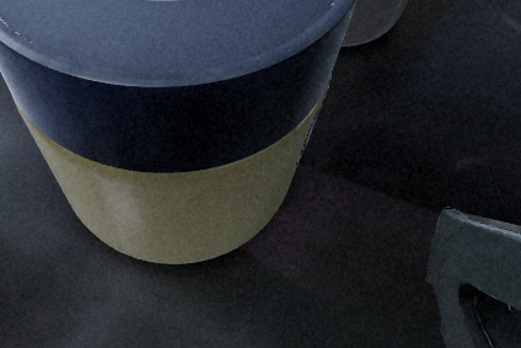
### What's the along-axis gap between the gripper tips and point (211, 271)? (in cm)
6.1

### you're the gripper. is point (412, 70) less than 10 cm from your fingertips?
No

### How far across, left or right, is point (211, 271) from the jaws? (in cm) Count left as positive.
-0.5

